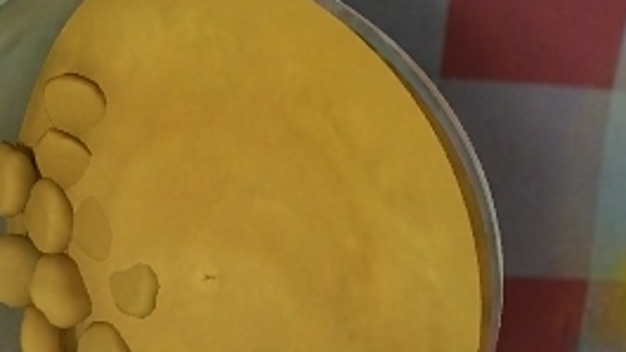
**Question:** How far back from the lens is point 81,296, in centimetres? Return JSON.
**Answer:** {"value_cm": 24}

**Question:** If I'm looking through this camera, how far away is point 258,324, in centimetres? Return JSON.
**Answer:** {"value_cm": 22}

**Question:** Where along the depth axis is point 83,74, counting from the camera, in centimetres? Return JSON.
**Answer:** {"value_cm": 23}

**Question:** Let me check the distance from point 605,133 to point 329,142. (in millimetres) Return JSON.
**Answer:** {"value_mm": 72}

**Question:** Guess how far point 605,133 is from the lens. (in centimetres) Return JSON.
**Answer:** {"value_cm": 24}

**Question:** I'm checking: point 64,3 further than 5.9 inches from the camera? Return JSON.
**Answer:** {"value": true}

